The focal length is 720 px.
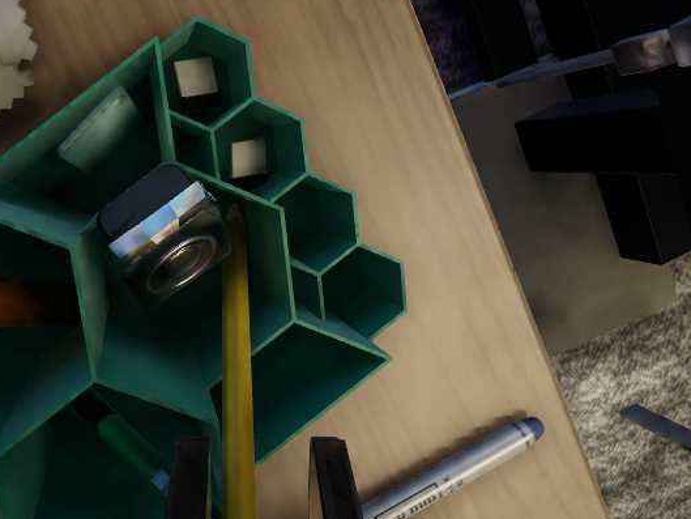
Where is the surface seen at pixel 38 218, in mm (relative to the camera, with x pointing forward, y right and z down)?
(165, -74, -10)

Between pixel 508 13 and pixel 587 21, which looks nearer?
pixel 587 21

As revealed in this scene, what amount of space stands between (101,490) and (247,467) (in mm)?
84

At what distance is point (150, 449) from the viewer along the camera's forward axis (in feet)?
0.603

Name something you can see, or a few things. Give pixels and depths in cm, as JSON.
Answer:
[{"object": "small rectangular block", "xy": [254, 161], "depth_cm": 23.4}]

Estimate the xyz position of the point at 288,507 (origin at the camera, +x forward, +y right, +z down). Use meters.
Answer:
(0.261, -0.022, 0.092)

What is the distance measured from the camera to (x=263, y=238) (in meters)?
0.214

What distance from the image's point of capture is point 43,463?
0.206 metres

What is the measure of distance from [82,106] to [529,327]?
18.0cm

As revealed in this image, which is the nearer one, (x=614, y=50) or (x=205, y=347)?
(x=205, y=347)

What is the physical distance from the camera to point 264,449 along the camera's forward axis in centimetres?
19.5

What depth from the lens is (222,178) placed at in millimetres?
237

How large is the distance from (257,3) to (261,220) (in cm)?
7.5

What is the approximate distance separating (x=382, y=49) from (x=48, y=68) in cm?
10.9

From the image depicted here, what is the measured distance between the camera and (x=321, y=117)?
24.6 centimetres

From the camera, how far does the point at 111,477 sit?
0.738 ft

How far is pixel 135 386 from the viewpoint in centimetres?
15.8

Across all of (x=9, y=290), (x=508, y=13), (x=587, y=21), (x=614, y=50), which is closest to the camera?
(x=9, y=290)
